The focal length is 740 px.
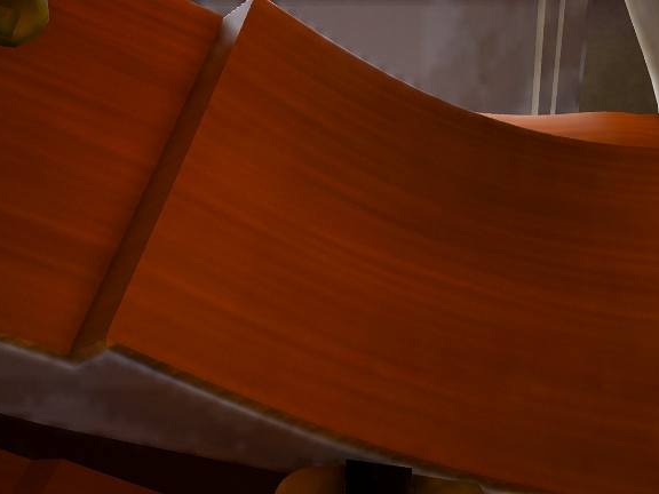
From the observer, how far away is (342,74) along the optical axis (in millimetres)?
163

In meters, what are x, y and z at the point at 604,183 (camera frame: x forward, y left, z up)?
(0.165, -0.062, 0.014)

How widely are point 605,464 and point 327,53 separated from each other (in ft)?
0.330

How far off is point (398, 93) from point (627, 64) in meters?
0.418

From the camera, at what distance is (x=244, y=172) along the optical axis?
5.40 inches

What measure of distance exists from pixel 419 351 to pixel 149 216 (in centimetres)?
5.3

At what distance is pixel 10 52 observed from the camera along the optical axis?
14.3 cm

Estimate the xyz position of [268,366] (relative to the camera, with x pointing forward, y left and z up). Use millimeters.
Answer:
(121, 10, -19)

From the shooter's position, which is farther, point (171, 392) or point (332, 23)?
point (332, 23)

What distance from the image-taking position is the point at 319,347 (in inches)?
5.00

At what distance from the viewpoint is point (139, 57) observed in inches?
6.01

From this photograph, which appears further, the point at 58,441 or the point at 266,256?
the point at 58,441

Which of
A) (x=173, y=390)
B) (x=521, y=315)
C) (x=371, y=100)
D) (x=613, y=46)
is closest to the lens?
(x=173, y=390)

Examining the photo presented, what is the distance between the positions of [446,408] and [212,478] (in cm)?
30.8

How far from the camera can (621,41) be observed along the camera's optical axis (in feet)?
1.673

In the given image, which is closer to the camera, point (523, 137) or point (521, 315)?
point (521, 315)

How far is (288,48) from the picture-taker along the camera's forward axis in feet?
0.518

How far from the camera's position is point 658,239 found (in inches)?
6.07

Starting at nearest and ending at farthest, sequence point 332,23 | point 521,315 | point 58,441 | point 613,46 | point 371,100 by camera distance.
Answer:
point 521,315
point 371,100
point 332,23
point 58,441
point 613,46

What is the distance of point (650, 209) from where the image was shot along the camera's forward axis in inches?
6.27

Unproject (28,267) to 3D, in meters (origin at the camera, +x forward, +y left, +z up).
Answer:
(0.123, 0.049, -0.003)
